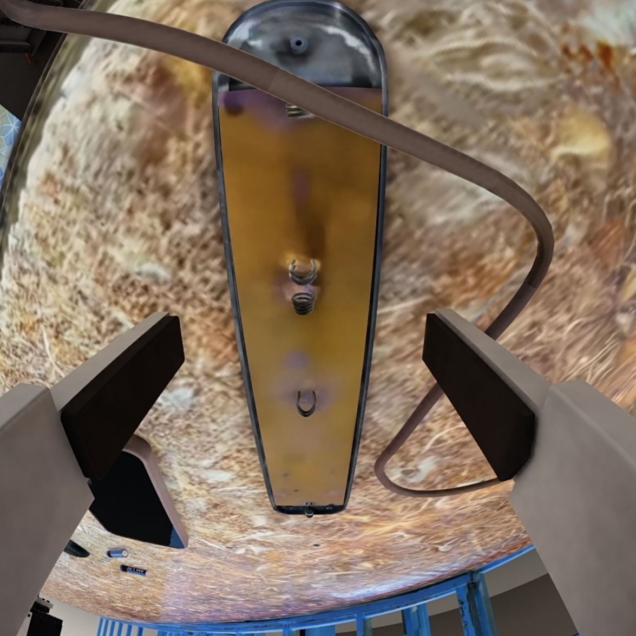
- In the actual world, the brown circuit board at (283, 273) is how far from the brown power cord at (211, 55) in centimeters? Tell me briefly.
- Best guess: 6 cm.
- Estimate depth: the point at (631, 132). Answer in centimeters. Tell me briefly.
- 8 cm, roughly.
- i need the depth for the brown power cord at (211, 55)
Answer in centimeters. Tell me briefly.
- Approximately 4 cm.
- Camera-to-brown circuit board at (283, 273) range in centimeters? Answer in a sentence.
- The camera is 10 cm from the brown circuit board at (283, 273).
